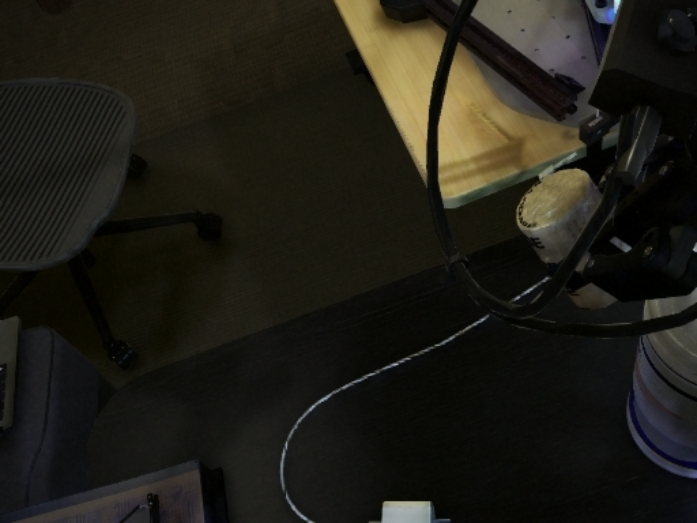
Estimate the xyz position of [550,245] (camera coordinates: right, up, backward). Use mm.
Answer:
(116, 9, -431)

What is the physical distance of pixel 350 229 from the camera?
1.792m

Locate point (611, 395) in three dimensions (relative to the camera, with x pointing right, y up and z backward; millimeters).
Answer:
(242, -123, -692)

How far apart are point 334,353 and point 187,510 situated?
0.690 feet

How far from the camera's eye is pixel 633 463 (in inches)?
25.80

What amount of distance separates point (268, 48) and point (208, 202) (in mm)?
572

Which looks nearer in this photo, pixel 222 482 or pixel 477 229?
pixel 222 482

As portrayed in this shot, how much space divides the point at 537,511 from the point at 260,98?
1.666 meters

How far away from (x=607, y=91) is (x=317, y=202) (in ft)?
5.253

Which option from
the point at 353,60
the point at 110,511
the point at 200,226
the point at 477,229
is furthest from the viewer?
the point at 353,60

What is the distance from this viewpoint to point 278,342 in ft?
2.645

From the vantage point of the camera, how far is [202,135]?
2092 mm

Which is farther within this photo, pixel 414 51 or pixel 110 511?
pixel 414 51

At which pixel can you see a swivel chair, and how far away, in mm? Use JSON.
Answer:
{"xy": [41, 221], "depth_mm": 1488}

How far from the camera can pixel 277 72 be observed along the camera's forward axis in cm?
216.4

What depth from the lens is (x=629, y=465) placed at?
65.6cm

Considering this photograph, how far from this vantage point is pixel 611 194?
26.0 cm

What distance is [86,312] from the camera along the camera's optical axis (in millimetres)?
1838
